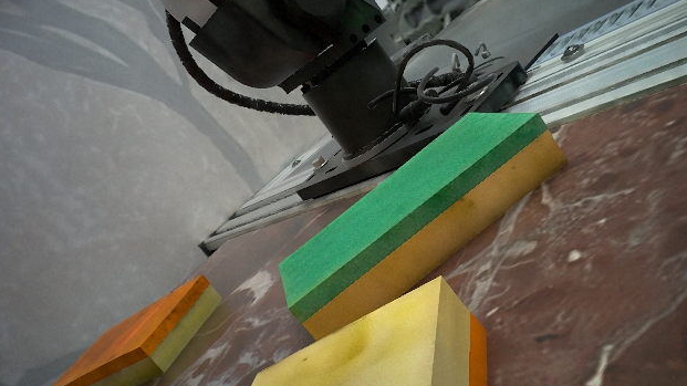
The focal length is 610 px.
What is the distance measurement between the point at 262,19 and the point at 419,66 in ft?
1.342

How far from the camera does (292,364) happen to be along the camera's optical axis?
17.9 centimetres

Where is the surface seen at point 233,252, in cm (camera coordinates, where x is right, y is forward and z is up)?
(-9.2, 51.4, -5.0)

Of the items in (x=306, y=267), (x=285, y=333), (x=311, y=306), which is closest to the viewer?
(x=311, y=306)

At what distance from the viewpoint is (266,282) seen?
0.364 metres

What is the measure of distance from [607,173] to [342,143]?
0.227m

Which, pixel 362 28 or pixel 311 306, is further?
pixel 362 28

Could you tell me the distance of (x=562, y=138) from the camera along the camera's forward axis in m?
0.251

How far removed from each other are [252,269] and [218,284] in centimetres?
4.4

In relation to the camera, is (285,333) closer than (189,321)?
Yes

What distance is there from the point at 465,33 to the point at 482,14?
62mm

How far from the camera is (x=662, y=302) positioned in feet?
0.438

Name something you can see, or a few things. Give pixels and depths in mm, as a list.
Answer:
- orange cleaning sponge (148, 342): 342 mm
- green cleaning sponge (446, 175): 230 mm

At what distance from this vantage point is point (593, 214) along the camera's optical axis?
0.184 m

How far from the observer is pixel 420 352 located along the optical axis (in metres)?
0.138

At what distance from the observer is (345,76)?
15.01 inches

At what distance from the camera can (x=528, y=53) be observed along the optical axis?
396mm

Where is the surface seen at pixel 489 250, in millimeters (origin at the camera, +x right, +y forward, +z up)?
(50, 209, -20)
